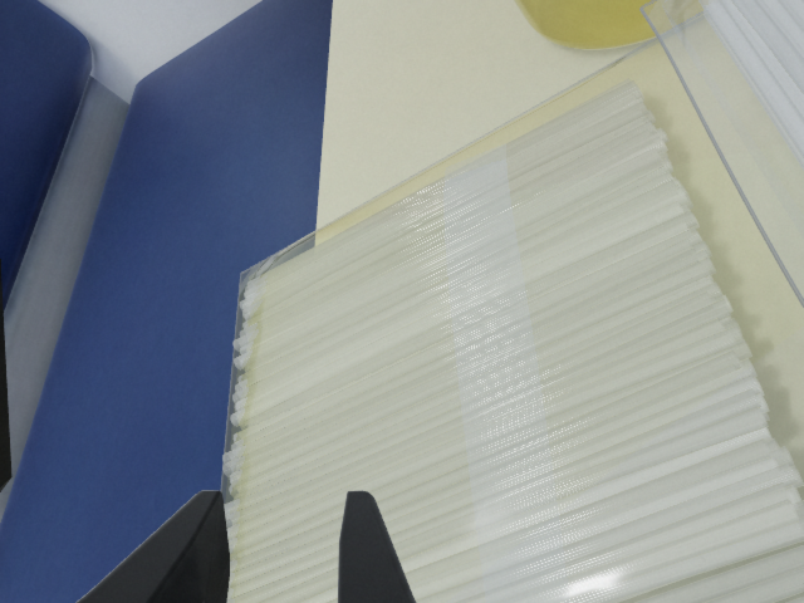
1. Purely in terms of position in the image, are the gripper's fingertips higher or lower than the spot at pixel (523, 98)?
Lower
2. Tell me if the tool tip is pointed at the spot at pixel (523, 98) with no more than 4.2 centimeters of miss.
No
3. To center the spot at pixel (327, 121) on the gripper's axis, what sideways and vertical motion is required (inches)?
1.0 inches to the left, then 3.6 inches down
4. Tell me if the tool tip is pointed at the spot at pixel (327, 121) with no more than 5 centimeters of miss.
No
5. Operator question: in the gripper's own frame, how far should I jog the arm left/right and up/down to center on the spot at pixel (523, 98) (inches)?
2.8 inches to the right, then 2.0 inches down
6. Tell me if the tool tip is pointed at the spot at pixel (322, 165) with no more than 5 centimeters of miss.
No
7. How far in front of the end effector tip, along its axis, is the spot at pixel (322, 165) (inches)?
About 15.3 inches
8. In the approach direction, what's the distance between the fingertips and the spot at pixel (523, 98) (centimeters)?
About 34.1 centimeters
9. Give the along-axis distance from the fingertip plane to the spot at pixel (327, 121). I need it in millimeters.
About 425 millimeters
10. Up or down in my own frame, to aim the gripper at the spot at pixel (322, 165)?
Down
